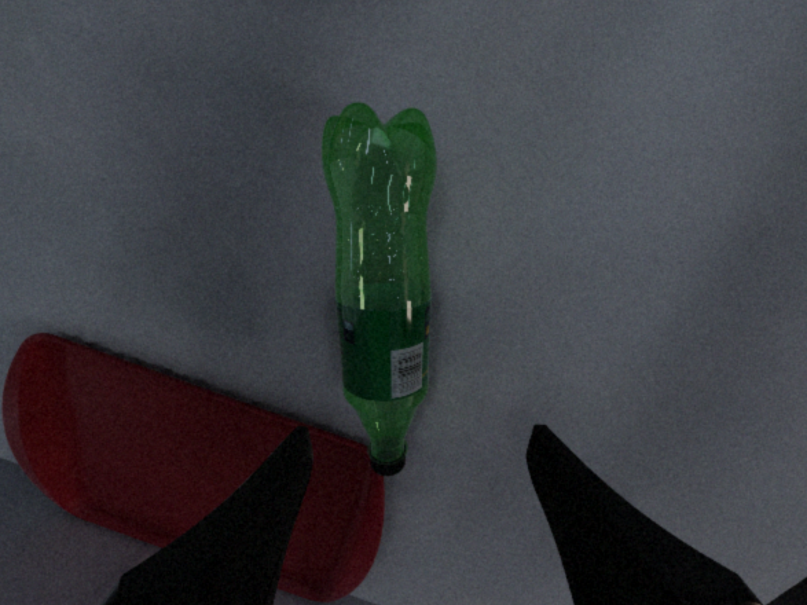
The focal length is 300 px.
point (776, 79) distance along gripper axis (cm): 9.8
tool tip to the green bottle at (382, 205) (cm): 11.6
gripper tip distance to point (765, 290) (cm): 24.4
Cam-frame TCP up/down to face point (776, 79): up
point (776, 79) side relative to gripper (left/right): right
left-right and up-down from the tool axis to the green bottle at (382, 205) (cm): left 1.8 / up 9.8
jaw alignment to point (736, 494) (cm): right 26.9 / down 12.8
